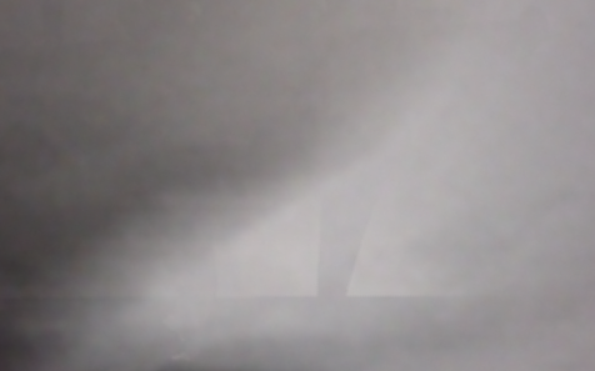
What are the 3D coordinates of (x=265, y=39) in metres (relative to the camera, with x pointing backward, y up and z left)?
(-0.030, 0.012, 0.003)

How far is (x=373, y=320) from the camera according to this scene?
0.071 m

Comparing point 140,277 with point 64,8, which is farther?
point 140,277

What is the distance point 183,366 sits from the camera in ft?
0.298

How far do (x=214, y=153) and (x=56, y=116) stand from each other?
1.5cm

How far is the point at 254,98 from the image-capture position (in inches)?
1.35

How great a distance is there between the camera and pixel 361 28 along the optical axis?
3.0 cm

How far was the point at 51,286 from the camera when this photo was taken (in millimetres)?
58

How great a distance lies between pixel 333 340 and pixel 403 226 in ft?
0.139

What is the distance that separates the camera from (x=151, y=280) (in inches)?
2.26

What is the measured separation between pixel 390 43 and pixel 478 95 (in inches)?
0.41

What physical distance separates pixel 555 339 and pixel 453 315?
0.099ft

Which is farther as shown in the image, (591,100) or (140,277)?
(140,277)

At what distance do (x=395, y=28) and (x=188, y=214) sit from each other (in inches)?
1.22

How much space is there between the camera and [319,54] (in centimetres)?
3.2

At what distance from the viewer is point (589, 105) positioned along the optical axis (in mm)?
36

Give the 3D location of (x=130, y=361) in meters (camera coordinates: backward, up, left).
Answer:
(-0.087, -0.046, 0.044)

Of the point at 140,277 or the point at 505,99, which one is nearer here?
the point at 505,99

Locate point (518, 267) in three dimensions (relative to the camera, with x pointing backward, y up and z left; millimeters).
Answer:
(-58, -13, -34)

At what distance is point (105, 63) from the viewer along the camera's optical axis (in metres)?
0.031
